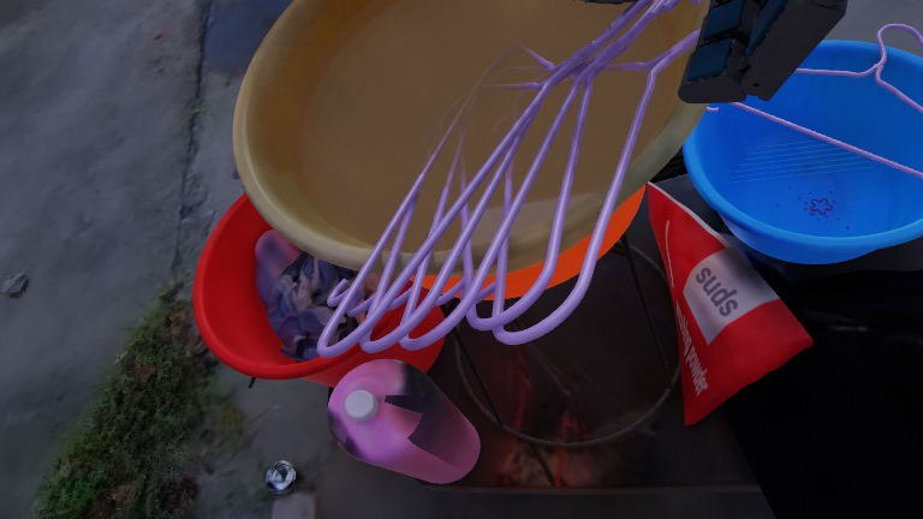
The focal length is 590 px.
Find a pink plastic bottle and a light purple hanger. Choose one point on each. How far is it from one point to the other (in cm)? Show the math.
Pink plastic bottle: pixel (445, 454), depth ≈ 72.3 cm
Light purple hanger: pixel (365, 269), depth ≈ 35.9 cm
Gap in the image plane ≈ 23.6 cm
Depth gap = 72.3 − 35.9 = 36.4 cm
Straight-line distance = √(gap in the image plane² + depth gap²) = √(23.6² + 36.4²) = 43.4 cm
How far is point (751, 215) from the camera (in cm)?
93.0
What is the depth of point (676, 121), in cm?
36.2
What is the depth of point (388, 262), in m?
0.355
